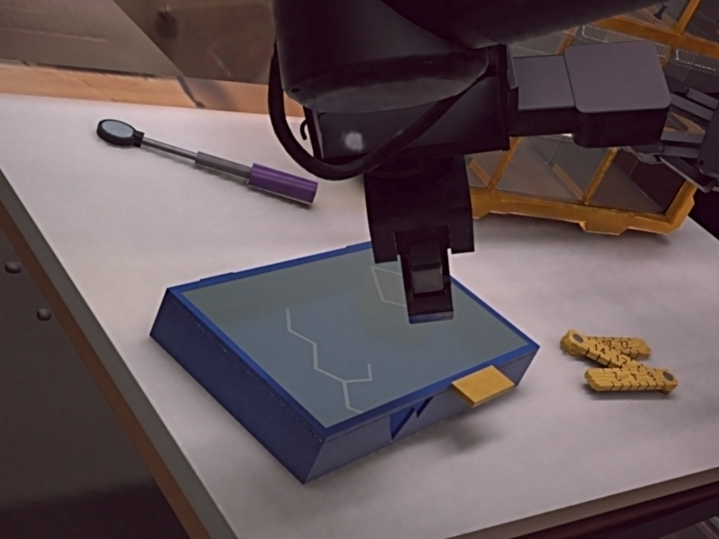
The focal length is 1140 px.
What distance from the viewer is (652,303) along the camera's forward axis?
1.066 metres

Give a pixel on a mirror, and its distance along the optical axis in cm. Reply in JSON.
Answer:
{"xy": [274, 184], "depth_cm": 93.6}

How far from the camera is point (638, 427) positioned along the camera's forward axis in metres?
0.861

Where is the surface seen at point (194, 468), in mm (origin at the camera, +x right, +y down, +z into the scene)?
(-91, 110, 630)

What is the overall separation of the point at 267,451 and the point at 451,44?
13.28 inches

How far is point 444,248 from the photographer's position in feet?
1.967

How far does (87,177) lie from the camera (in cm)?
85.0

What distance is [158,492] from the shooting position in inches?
59.23

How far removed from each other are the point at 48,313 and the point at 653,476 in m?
0.432

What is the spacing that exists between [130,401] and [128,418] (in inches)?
0.45

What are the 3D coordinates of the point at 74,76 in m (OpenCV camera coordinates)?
(-0.258, -0.175, 1.033)

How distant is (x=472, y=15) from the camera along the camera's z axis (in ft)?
1.235

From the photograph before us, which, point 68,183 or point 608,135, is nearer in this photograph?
point 608,135

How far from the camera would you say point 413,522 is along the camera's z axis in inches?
26.18

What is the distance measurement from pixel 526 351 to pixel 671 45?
1.314ft

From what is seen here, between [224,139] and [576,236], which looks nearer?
[224,139]

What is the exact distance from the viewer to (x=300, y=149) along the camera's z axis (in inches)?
20.68

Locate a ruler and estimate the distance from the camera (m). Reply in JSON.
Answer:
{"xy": [617, 349], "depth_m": 0.941}

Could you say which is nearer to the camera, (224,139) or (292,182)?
(292,182)
